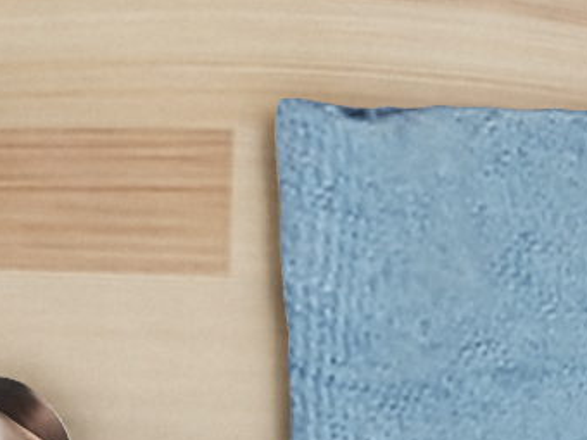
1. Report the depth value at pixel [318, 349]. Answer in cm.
12 centimeters
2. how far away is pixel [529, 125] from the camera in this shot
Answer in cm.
13 centimeters
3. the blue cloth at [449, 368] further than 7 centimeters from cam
yes
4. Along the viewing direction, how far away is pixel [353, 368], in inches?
5 inches
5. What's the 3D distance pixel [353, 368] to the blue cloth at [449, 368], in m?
0.02 meters
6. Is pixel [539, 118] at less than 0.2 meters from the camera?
yes
